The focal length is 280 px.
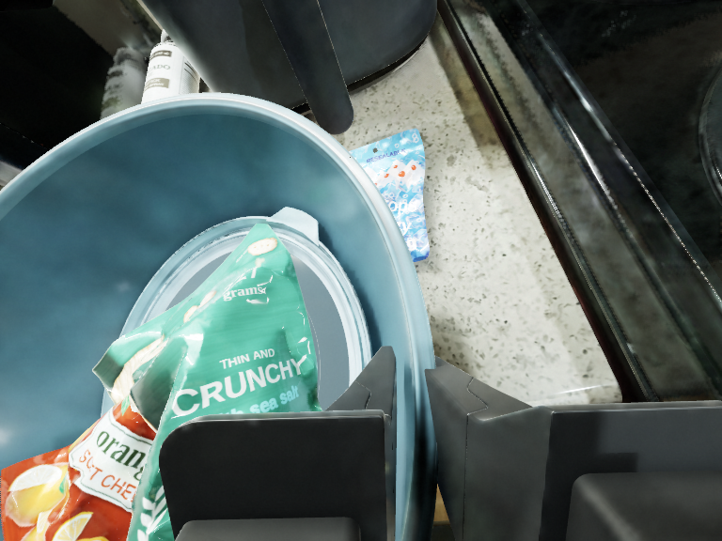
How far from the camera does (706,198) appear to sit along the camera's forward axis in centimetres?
14.3

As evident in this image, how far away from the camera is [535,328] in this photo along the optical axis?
0.188 m

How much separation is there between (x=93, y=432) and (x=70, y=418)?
63mm

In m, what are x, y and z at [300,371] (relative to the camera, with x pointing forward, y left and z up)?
(0.153, 0.033, -0.056)

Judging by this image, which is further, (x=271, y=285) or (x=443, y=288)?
(x=443, y=288)

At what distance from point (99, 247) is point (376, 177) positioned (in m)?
0.226

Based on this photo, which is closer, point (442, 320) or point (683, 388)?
point (683, 388)

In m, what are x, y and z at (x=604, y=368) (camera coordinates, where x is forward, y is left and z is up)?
(0.172, -0.151, -0.061)

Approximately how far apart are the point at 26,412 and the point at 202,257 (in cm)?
15.0

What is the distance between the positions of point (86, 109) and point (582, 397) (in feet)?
1.539

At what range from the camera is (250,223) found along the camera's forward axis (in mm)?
209

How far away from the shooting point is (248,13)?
21.6 cm

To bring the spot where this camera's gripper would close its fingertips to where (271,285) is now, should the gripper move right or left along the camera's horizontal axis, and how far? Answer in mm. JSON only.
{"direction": "left", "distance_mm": 67}

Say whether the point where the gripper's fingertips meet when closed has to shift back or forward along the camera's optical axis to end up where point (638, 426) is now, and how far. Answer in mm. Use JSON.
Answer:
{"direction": "back", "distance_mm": 74}

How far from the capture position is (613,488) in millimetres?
33

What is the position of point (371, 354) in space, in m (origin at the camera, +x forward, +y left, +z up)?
(0.146, -0.006, -0.044)

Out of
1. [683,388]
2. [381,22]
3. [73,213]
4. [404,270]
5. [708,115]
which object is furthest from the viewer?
[381,22]

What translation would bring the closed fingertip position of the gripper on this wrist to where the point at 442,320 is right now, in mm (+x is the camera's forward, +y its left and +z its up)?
(97, -46, -3)

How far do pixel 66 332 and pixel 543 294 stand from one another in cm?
35.3

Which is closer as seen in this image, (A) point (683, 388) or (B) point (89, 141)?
(A) point (683, 388)

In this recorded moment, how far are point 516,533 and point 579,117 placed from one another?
20.5 centimetres

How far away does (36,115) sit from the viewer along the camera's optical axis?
0.223 meters

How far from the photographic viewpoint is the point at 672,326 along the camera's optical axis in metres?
0.126

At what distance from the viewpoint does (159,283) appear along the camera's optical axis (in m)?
0.235

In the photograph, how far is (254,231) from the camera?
0.205 metres

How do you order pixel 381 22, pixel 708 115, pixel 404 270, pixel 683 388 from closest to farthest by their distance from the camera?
pixel 404 270, pixel 683 388, pixel 708 115, pixel 381 22

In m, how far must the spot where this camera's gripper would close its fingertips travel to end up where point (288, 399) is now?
0.064
